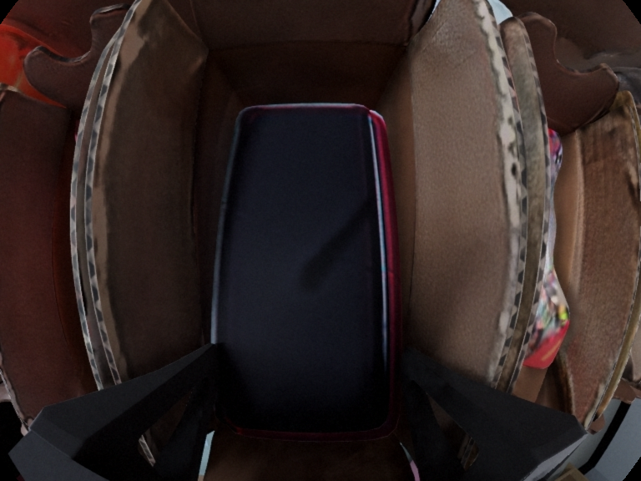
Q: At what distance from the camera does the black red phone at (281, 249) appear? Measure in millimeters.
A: 115 millimeters
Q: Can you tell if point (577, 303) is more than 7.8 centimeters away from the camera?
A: Yes
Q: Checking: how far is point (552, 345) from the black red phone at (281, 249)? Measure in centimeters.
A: 17.7 centimeters
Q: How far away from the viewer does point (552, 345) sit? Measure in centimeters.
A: 11.5 centimeters
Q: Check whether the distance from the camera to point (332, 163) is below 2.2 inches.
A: No
